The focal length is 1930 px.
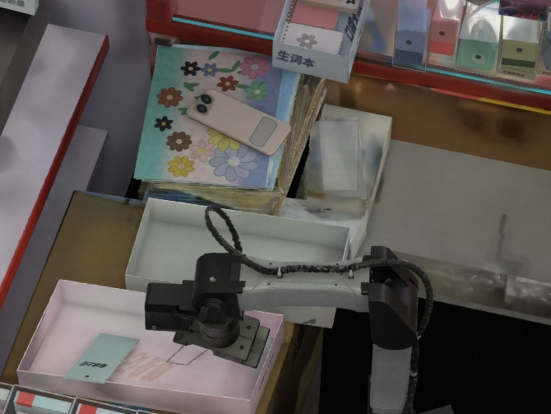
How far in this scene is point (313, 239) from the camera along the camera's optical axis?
122.17 inches

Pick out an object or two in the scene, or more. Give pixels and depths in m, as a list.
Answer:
- picture book (252, 86): 3.202 m
- price card (113, 353): 2.962 m
- beige phone (218, 104): 3.167 m

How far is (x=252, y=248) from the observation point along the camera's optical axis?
311.1 cm

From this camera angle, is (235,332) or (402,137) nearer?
(235,332)

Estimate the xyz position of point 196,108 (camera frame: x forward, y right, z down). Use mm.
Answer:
(3162, -128, -161)

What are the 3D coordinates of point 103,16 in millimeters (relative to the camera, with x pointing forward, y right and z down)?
(3293, -293, -323)

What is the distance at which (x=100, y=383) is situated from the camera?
289.1cm

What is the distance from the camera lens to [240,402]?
9.420 ft

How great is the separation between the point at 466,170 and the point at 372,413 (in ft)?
2.214

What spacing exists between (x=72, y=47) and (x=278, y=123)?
0.410m

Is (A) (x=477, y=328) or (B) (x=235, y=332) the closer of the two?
(B) (x=235, y=332)

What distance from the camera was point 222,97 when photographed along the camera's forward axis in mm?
3176

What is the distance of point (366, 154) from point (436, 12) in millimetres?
320

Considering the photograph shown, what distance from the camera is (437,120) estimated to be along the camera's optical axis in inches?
131.46

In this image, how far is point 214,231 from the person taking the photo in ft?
8.462

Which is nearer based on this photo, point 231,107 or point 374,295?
point 374,295

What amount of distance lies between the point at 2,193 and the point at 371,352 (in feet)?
2.456

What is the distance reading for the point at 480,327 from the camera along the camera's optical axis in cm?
330.2
